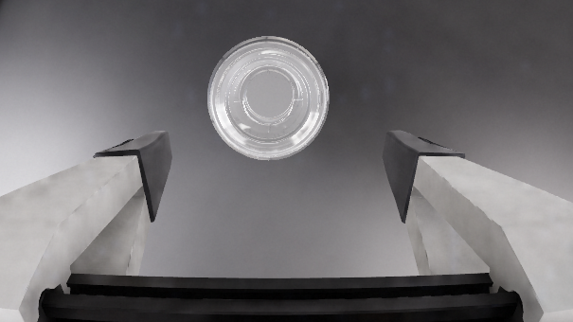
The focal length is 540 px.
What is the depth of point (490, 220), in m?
0.095
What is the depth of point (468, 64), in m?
0.234
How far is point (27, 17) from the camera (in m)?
0.219
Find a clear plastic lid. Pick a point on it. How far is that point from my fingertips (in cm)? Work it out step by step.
Where the fingertips would meet: pixel (277, 157), depth ≈ 16.7 cm
Clear plastic lid: pixel (257, 116), depth ≈ 20.2 cm
Ahead = object depth − fingertip depth = 20.2 − 16.7 = 3.5 cm
Right of the fingertips ≈ -0.9 cm
Down from the fingertips ≈ -1.7 cm
Total distance = √(ahead² + right² + down²) = √(3.5² + (-0.9)² + (-1.7)²) = 4.0 cm
